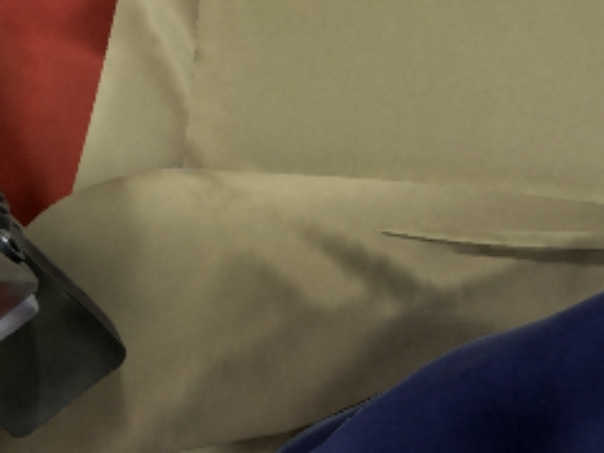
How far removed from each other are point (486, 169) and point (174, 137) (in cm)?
5.1

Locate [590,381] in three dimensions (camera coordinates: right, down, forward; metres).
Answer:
(0.041, 0.022, 0.862)

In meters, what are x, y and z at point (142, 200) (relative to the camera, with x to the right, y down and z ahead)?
(-0.023, -0.004, 0.896)

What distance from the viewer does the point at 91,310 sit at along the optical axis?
89.4cm

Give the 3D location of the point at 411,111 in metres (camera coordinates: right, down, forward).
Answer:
(0.017, -0.017, 0.929)

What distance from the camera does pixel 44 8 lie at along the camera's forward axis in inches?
39.06

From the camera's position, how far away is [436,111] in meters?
0.930

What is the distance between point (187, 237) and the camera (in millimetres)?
902

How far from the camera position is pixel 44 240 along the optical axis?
889 millimetres

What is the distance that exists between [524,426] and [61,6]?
0.157 meters

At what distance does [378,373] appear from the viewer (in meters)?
0.934

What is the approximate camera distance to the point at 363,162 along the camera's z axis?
921 millimetres

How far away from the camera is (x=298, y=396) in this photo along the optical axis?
927mm

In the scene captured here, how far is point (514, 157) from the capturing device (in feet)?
3.054
